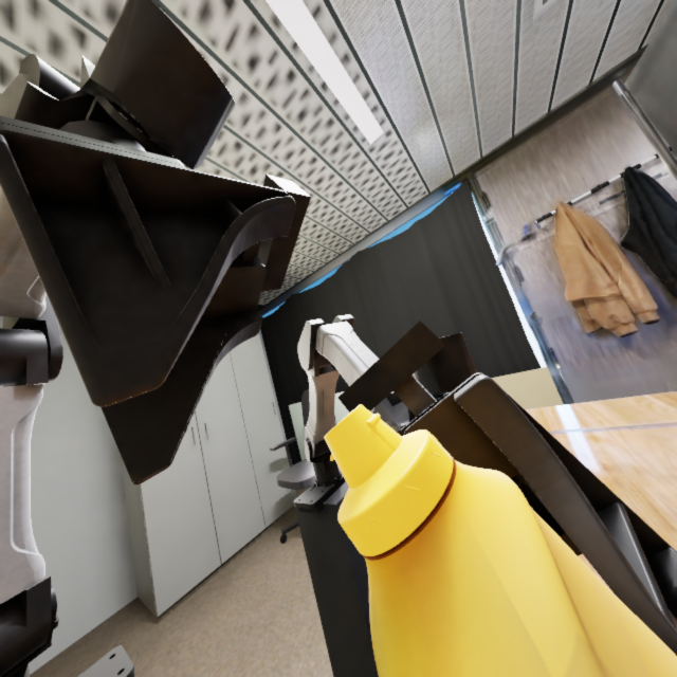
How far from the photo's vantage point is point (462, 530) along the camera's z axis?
54mm

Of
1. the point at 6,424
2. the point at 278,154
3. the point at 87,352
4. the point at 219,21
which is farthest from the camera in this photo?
the point at 278,154

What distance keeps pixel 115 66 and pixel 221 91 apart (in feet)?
0.164

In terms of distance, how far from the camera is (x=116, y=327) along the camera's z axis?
59 mm

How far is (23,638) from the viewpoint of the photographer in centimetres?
21.2

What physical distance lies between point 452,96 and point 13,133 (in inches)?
74.48

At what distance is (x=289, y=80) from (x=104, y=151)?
4.683 feet

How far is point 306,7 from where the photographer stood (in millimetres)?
827

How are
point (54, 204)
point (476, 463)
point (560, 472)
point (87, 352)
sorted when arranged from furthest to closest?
point (476, 463) → point (560, 472) → point (54, 204) → point (87, 352)

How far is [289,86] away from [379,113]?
497mm

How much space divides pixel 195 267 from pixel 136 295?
0.023m

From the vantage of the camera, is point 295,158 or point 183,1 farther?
point 295,158

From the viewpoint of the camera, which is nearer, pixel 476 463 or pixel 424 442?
pixel 424 442

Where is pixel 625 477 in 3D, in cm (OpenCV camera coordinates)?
(42.7, 20.7, 34.5)

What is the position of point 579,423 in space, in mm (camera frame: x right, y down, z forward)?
(569, 201, 549)

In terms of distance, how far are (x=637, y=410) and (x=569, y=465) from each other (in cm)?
71.6

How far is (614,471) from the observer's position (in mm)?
365

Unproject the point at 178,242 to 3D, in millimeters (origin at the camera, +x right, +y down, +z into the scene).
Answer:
(-61, -36, 88)

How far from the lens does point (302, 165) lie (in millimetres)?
1412

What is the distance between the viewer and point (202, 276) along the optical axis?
0.272 ft

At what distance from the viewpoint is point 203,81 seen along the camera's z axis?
13.2cm

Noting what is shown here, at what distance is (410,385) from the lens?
0.615ft

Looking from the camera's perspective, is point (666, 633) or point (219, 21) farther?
point (219, 21)
